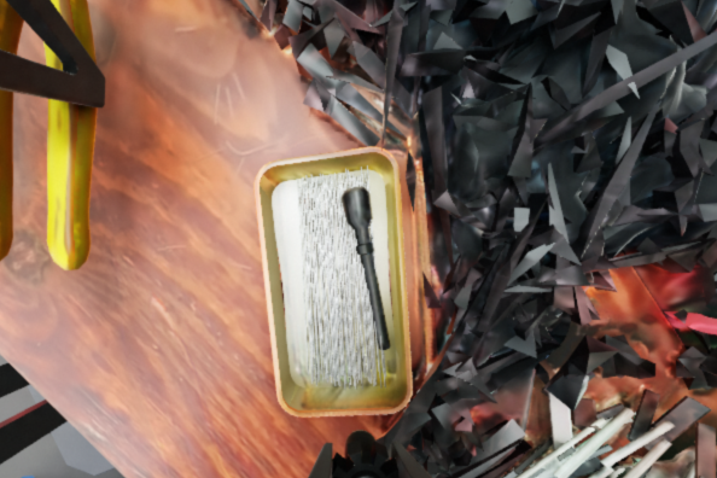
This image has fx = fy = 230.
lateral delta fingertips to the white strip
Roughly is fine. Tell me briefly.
For the white strip: 12cm to the right.
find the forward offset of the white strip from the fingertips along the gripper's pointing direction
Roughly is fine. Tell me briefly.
4cm or so.
